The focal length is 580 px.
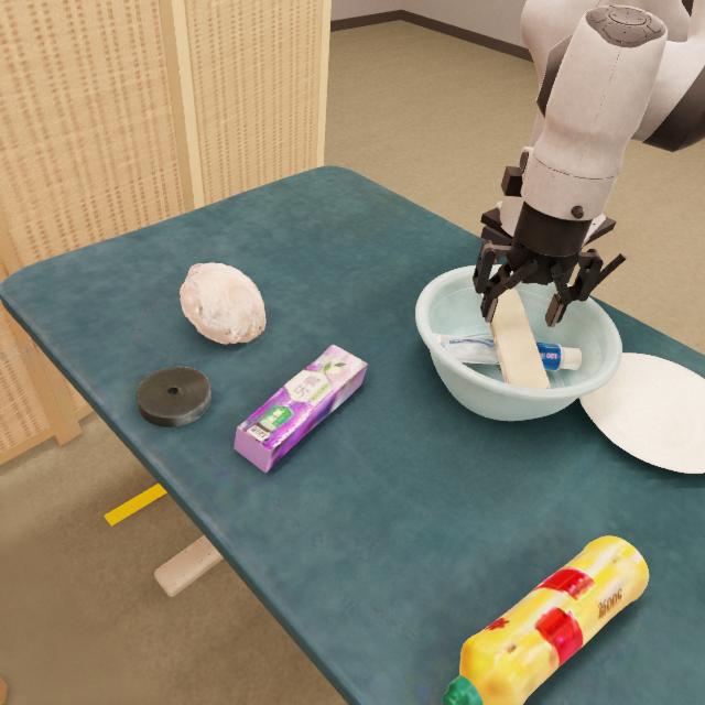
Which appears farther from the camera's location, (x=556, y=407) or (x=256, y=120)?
(x=256, y=120)

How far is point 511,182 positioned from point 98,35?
93.9cm

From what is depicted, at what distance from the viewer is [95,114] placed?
121.9cm

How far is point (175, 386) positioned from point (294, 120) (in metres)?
1.207

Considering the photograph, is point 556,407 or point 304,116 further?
point 304,116

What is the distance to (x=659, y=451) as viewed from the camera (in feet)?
2.362

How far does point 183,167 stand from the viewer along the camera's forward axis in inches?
58.12

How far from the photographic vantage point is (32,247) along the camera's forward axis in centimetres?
123.6

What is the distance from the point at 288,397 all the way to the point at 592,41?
1.528 ft

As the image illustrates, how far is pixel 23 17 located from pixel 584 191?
3.343 ft

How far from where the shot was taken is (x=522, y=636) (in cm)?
48.2

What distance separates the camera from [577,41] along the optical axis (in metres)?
0.518

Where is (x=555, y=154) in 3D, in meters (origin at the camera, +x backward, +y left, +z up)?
(-0.567, -0.197, 0.192)

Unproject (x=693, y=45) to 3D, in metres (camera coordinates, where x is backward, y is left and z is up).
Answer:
(-0.572, -0.333, 0.300)

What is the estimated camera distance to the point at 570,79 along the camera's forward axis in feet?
1.731

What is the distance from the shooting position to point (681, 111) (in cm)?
57.4

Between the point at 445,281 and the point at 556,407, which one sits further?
the point at 445,281
